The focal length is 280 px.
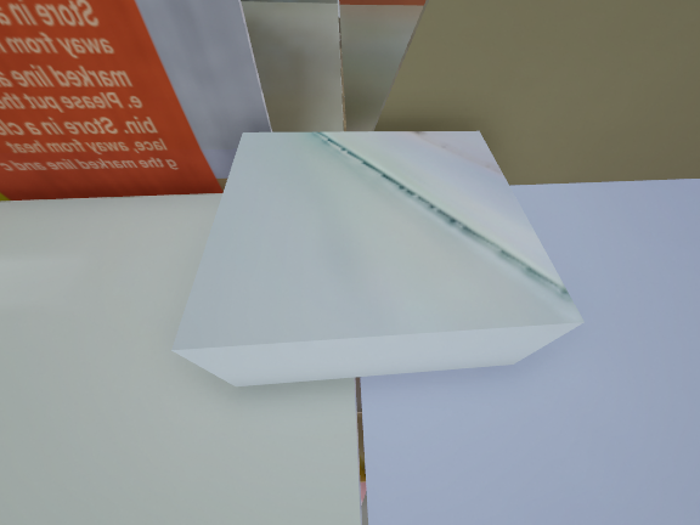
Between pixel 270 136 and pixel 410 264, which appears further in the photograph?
pixel 270 136

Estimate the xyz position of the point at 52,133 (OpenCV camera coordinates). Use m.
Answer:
(-0.118, -0.052, 0.124)

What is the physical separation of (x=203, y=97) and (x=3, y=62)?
63 mm

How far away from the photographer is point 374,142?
101mm

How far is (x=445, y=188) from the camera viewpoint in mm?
86

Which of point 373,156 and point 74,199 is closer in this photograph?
point 373,156

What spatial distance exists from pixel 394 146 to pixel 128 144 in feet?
0.372

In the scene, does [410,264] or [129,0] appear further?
[129,0]

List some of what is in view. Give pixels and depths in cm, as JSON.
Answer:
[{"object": "white box", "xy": [314, 281], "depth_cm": 6.8}]

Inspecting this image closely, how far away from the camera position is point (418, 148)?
3.87 inches

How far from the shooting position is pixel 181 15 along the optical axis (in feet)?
0.316

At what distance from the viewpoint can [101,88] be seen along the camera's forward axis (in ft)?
0.367

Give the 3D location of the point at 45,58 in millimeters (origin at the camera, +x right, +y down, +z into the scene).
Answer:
(-103, -70, 106)

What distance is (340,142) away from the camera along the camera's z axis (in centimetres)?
10.1

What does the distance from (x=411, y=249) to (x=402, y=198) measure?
0.78 inches

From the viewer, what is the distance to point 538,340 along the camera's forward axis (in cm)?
6.8

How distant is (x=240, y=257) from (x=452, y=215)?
60 mm

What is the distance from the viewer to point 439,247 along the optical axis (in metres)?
0.073
